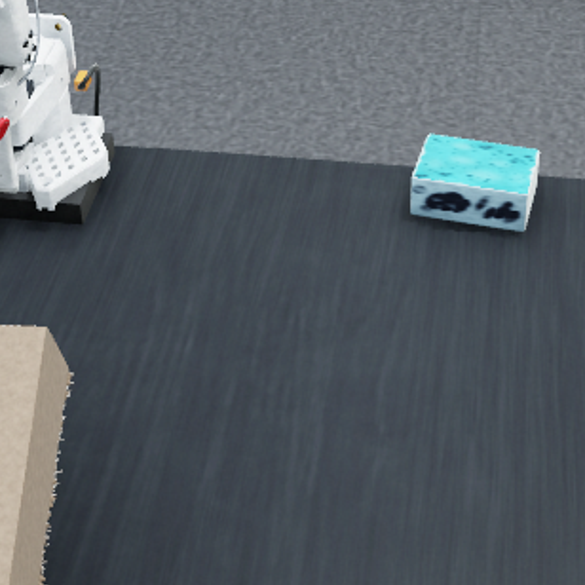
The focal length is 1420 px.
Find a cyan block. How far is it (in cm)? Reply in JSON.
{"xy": [490, 175], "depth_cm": 87.0}
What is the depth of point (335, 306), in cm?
82.2
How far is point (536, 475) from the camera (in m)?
0.719
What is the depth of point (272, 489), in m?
0.714
